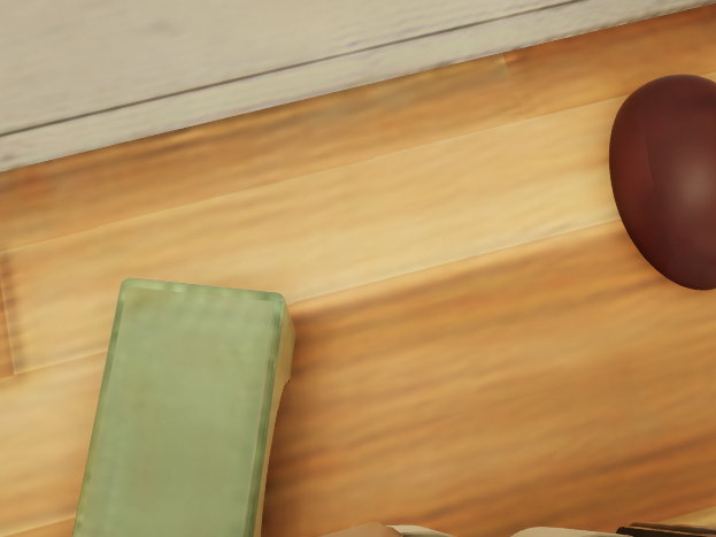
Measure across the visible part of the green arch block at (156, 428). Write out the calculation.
True span ≈ 3.0 cm
Edges: (94, 417), (269, 449)
Span in pixels = sqrt((269 - 94)^2 + (449 - 417)^2) = 178 px
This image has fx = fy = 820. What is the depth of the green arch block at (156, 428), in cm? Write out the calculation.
Distance = focal length * true span / span in pixels = 820 * 3.0 / 178 = 13.8 cm
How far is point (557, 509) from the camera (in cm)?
16.2
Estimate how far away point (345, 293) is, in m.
0.174
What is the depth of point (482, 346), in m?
0.171
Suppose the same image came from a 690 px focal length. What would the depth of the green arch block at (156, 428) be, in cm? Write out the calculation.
Distance = focal length * true span / span in pixels = 690 * 3.0 / 178 = 11.6 cm
